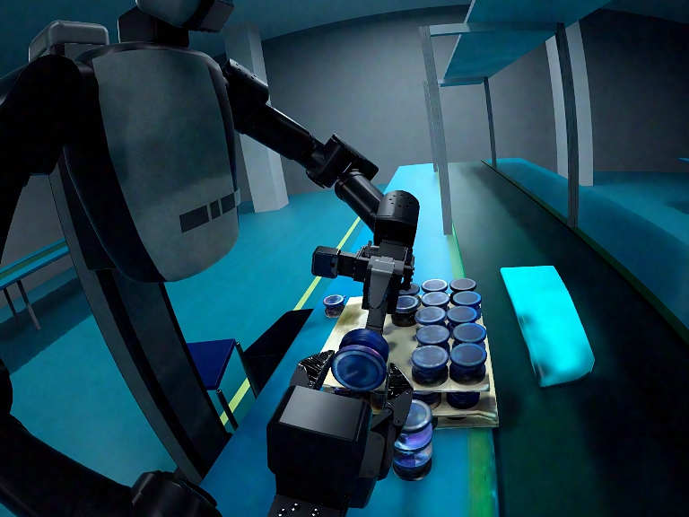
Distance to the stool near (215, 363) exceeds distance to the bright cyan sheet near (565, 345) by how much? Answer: Roughly 0.526 m
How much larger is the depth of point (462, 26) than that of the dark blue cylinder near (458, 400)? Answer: Roughly 0.630 m
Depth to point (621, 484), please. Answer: Roughly 0.342 m
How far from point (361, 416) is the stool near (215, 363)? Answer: Roughly 1.186 m
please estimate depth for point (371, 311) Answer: Roughly 0.527 m
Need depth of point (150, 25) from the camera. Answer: Roughly 0.369 m
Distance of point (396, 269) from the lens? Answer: Roughly 0.516 m
